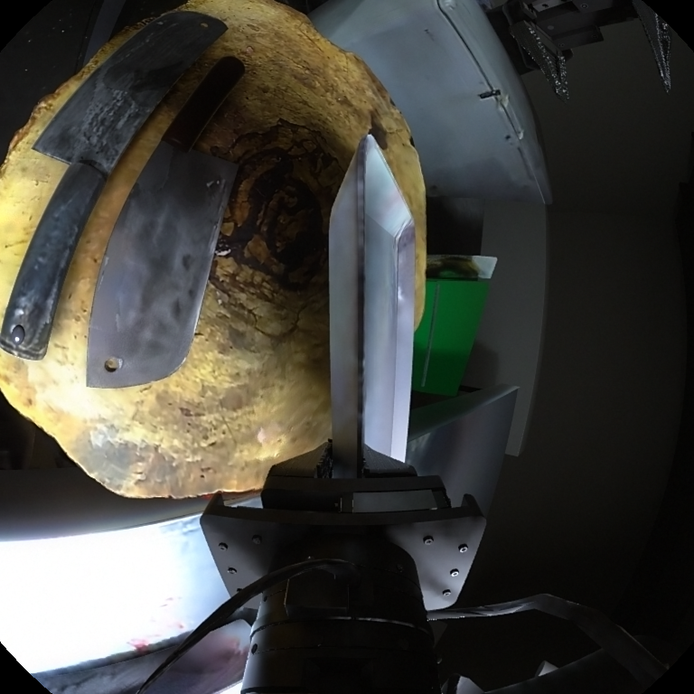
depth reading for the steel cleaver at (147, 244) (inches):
8.3
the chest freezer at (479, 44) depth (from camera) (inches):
26.0
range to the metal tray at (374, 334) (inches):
8.8
